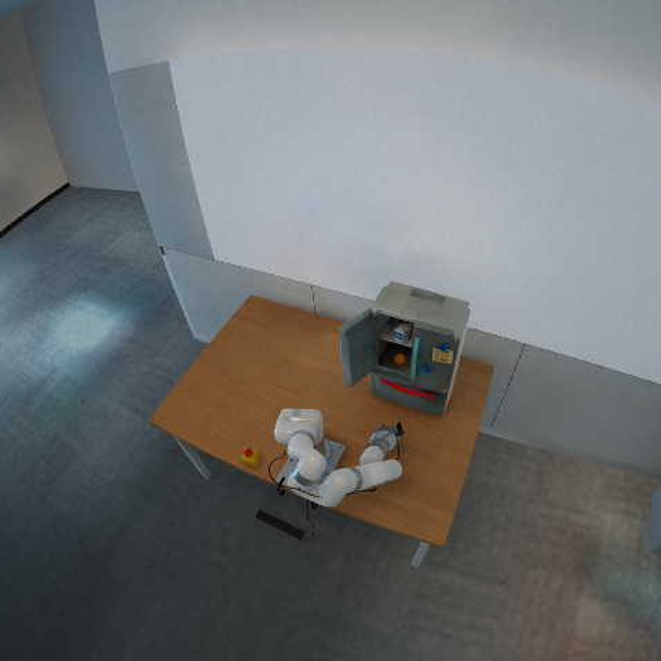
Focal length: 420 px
<question>Tell me how wide the toy fridge at (372, 340) is. (in centimeters) A rough figure will do.</question>
<answer>51 cm</answer>
<question>what depth is the toy fridge at (372, 340) at
(in centimeters) A rough figure will do.</question>
<answer>174 cm</answer>
